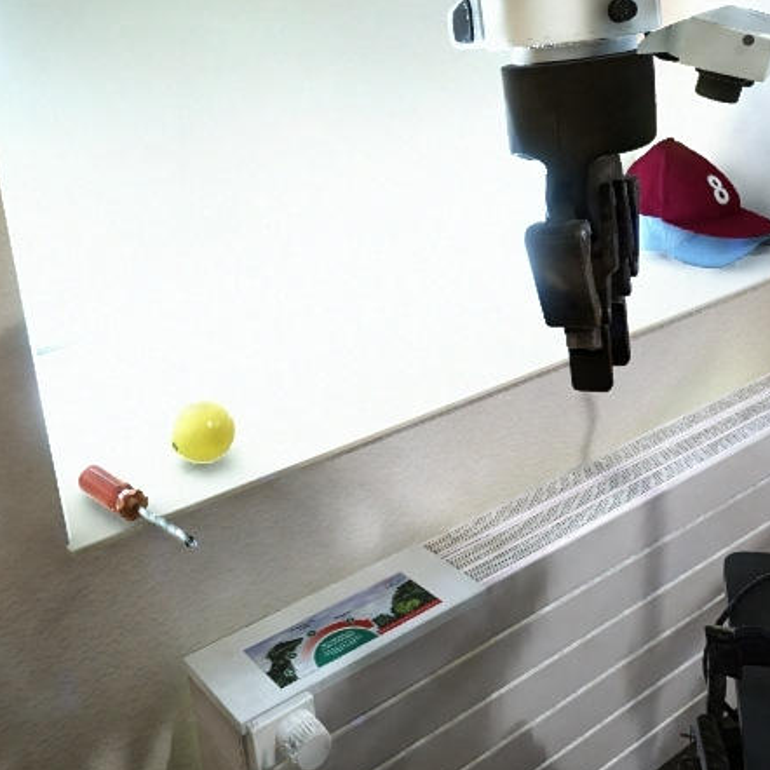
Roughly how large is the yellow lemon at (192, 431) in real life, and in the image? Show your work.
Actual span ≈ 6.6 cm
Endpoints: (168, 431), (234, 431)
Span in pixels = 234 - 168 = 66 px
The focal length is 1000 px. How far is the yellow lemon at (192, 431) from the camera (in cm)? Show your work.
Depth = focal length · actual span / span in pixels = 1000 · 6.6 / 66 = 100.0 cm
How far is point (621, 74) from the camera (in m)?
0.472
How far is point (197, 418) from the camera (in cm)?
100.5
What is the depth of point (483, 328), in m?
1.359
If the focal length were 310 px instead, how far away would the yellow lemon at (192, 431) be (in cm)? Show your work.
Depth = focal length · actual span / span in pixels = 310 · 6.6 / 66 = 31.0 cm
